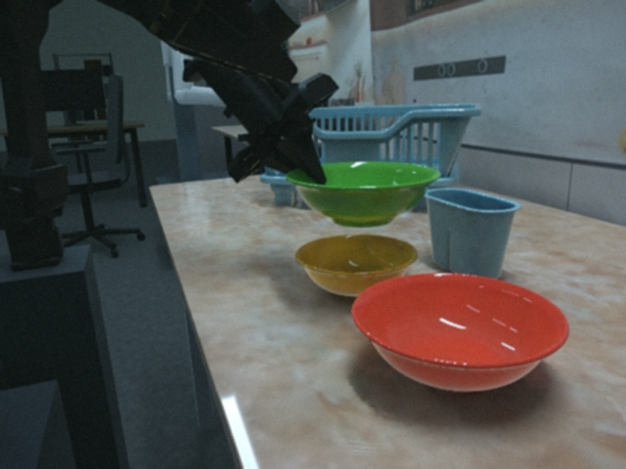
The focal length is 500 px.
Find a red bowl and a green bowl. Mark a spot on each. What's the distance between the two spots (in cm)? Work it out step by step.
Red bowl: pixel (479, 347), depth ~ 44.4 cm
Green bowl: pixel (368, 193), depth ~ 48.8 cm
Gap in the image plane ~ 17.0 cm
Depth gap = 48.8 - 44.4 = 4.4 cm
Distance = sqrt(gap in the image plane**2 + depth gap**2) = sqrt(17.0**2 + 4.4**2) = 17.6 cm
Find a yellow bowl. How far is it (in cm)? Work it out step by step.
Pixel: (345, 277)
Edges: (303, 266), (408, 266)
Size in the image = 408 - 303 = 105 px
Actual size ~ 11.7 cm
Depth = focal length * actual size / size in the image = 500 * 11.7 / 105 = 55.7 cm
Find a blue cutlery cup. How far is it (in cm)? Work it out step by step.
Pixel: (457, 232)
Edges: (429, 223), (508, 242)
Size in the image = sqrt((508 - 429)**2 + (242 - 223)**2) = 81 px
Actual size ~ 10.9 cm
Depth = focal length * actual size / size in the image = 500 * 10.9 / 81 = 67.3 cm
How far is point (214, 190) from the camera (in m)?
1.262
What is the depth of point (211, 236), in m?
0.855
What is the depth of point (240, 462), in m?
0.334
